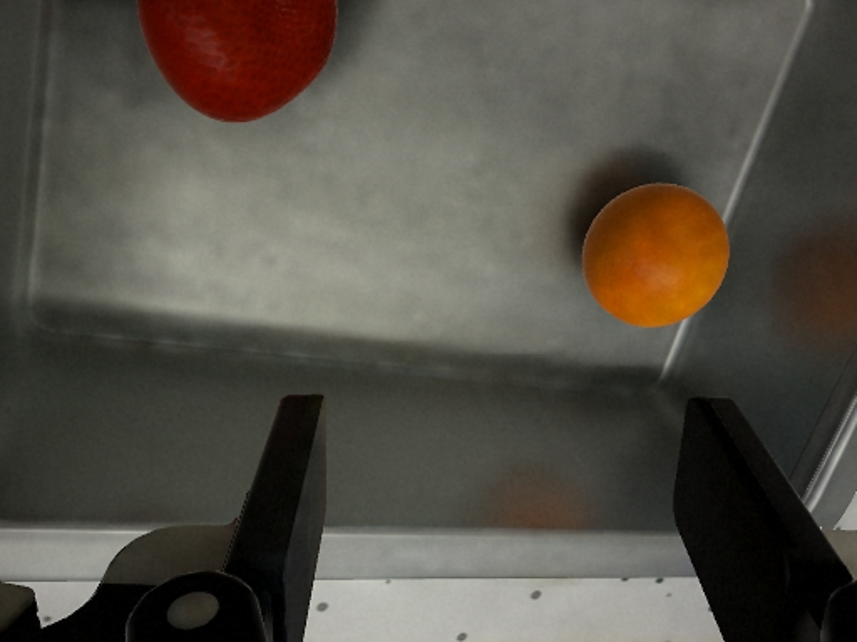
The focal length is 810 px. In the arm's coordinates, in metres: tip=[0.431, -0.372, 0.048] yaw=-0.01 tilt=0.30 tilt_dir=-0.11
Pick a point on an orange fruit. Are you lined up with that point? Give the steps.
Orange fruit: pixel (667, 266)
Where the gripper would land: (337, 215)
Offset right in the picture ≈ 0.082 m
Offset up in the picture ≈ -0.010 m
Picture right, in the arm's axes = (cos(yaw), sin(yaw)) = (cos(-0.01), sin(-0.01)) = (1.000, -0.010)
Picture up, in the arm's axes = (-sin(yaw), cos(yaw)) = (0.010, 1.000)
Move = offset right × picture right + offset up × picture up = 0.082 × (1.000, -0.010) + (-0.010) × (0.010, 1.000) = (0.082, -0.011) m
New position = tip + move = (0.431, -0.372) + (0.082, -0.011) = (0.513, -0.383) m
Distance to move = √(0.082² + (-0.011)²) = 0.083 m
Lined up (within 0.02 m)? 0.083 ≥ 0.02, so no
